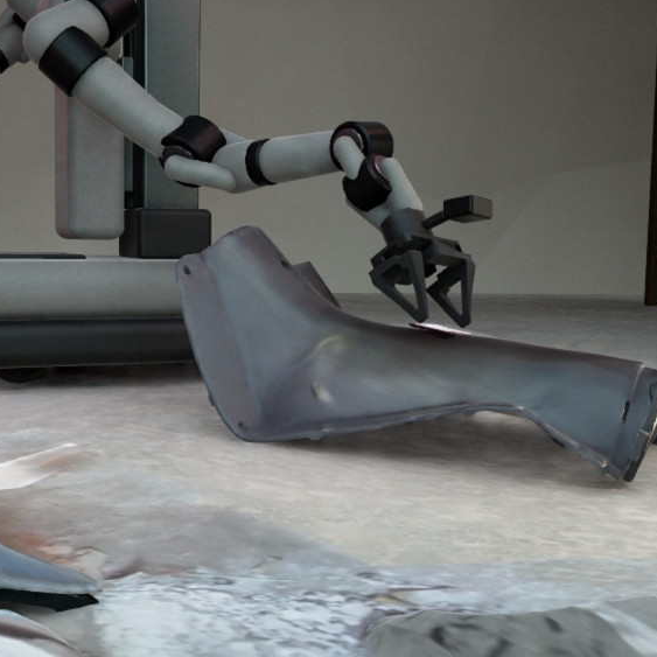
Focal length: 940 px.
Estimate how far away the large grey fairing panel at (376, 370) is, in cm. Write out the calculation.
True span ≈ 52.0 cm
Endpoints: (183, 314), (647, 449)
Apparent span = √((647 - 183)² + (449 - 314)²) = 483 px
Depth = focal length × true span / apparent span = 940 × 52.0 / 483 = 101.2 cm
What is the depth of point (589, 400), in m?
0.941
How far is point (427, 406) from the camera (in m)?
0.984
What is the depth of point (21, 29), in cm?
192.8
